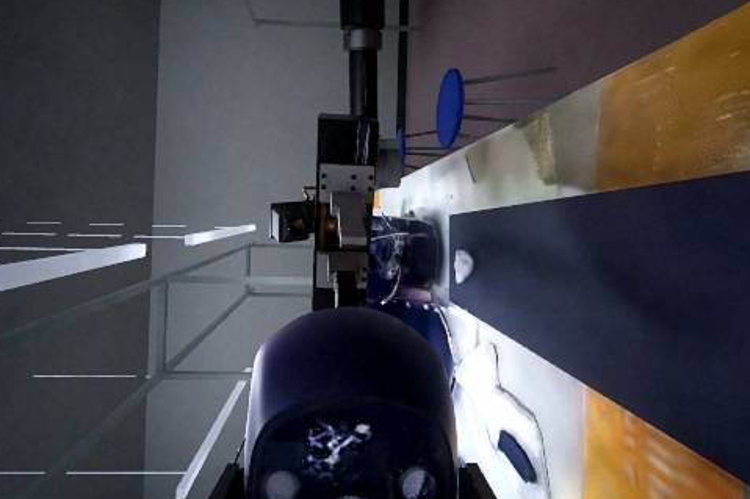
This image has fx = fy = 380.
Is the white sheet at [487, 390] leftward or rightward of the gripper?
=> right
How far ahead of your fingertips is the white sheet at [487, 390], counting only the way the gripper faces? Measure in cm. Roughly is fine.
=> 18 cm
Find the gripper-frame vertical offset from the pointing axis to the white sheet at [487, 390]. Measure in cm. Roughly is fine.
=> 5 cm down
